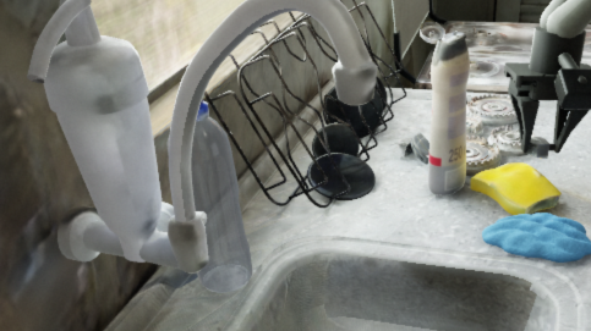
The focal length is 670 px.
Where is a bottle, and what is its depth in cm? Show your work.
Position in the image: (444, 132)
Opposite edges: (443, 28), (453, 192)
Size in pixels = sqrt((453 - 443)^2 + (192 - 28)^2) = 164 px
Real size ≈ 21.1 cm
Distance = focal length * real size / size in pixels = 670 * 21.1 / 164 = 86.2 cm
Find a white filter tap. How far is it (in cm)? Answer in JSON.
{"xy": [111, 73], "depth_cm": 47.4}
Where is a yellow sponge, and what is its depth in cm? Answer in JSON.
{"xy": [526, 187], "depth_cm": 85.6}
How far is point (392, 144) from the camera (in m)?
1.04
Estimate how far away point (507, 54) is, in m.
1.63
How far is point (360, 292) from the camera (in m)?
0.82
